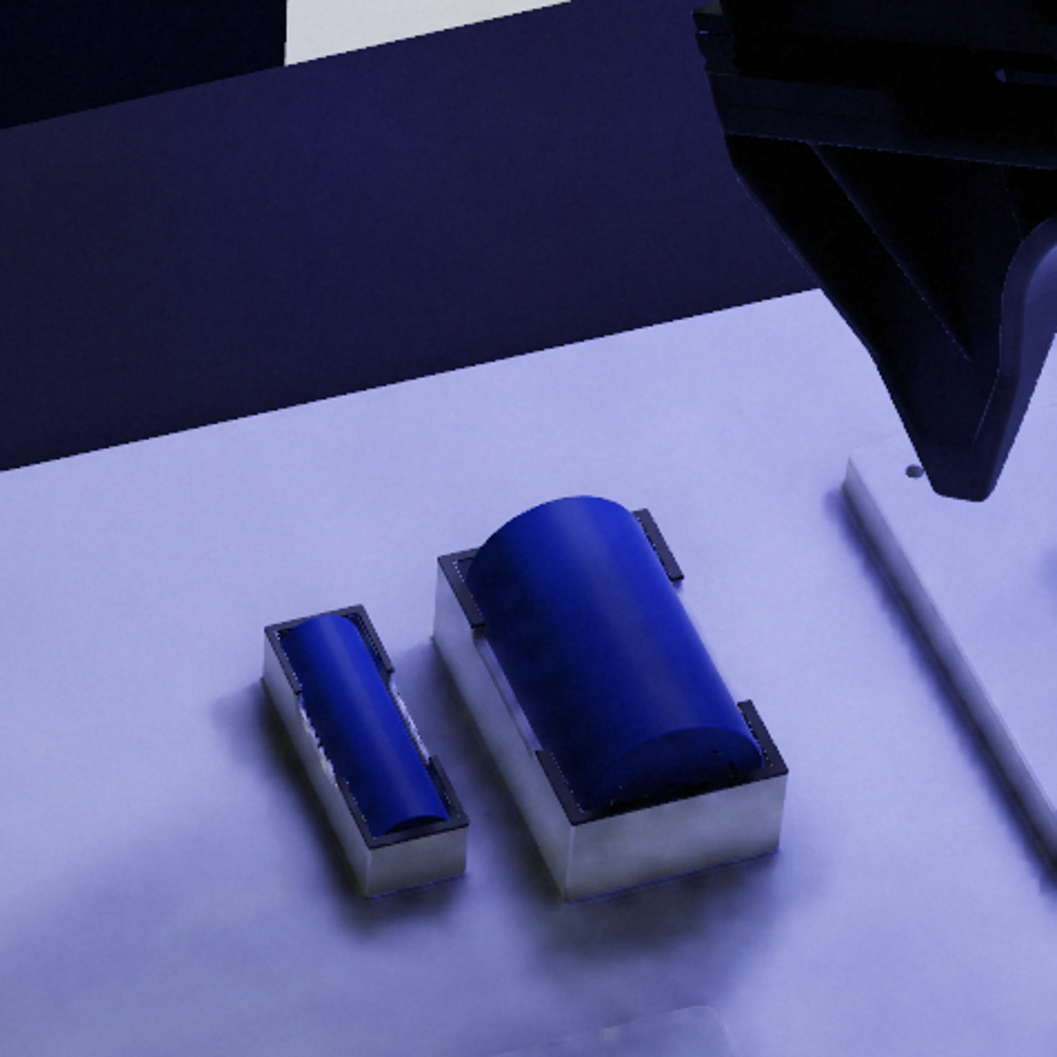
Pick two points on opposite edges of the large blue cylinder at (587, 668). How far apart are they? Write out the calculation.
Real size ~ 3.2 cm
Endpoints: (519, 705), (688, 615)
Size in the image = sqrt((688 - 519)**2 + (705 - 615)**2) = 191 px
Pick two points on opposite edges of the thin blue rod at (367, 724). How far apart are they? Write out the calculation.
Real size ~ 1.4 cm
Endpoints: (322, 747), (397, 710)
Size in the image = sqrt((397 - 322)**2 + (747 - 710)**2) = 84 px
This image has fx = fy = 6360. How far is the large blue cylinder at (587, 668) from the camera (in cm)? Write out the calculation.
Depth = focal length * real size / size in the image = 6360 * 3.2 / 191 = 106.6 cm
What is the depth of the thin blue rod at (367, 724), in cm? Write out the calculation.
Depth = focal length * real size / size in the image = 6360 * 1.4 / 84 = 106.0 cm
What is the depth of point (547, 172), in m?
1.205
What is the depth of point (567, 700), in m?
1.067
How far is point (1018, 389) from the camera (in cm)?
100.4
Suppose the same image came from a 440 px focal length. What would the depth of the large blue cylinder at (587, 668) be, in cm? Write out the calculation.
Depth = focal length * real size / size in the image = 440 * 3.2 / 191 = 7.4 cm
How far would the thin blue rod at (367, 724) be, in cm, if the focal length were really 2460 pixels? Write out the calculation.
Depth = focal length * real size / size in the image = 2460 * 1.4 / 84 = 41.0 cm
